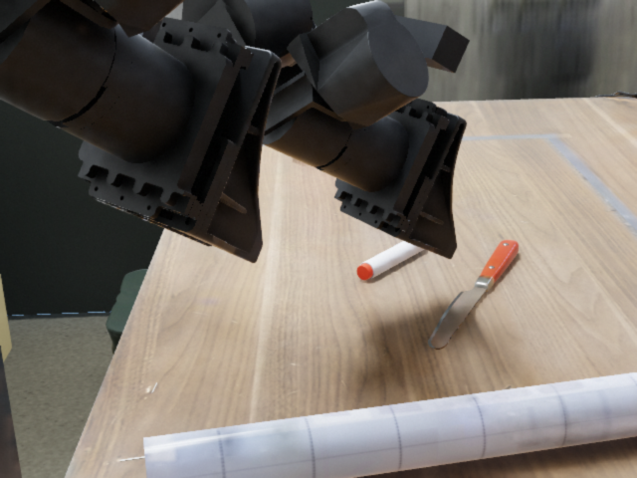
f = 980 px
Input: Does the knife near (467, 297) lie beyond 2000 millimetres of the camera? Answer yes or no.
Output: no
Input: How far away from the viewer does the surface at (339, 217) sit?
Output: about 1002 millimetres
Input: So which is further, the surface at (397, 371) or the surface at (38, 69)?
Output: the surface at (397, 371)
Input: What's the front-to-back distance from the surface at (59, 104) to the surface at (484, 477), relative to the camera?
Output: about 150 millimetres
